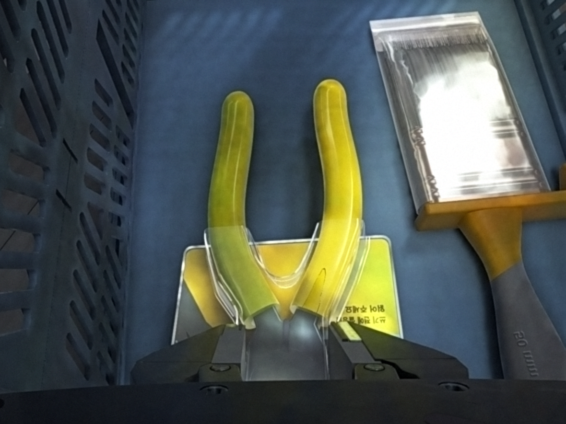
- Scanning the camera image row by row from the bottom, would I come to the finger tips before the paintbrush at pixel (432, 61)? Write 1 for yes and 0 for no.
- 1
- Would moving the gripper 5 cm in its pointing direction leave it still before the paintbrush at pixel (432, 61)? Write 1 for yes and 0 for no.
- 1
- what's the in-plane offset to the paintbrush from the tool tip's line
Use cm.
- right 6.6 cm, up 10.9 cm
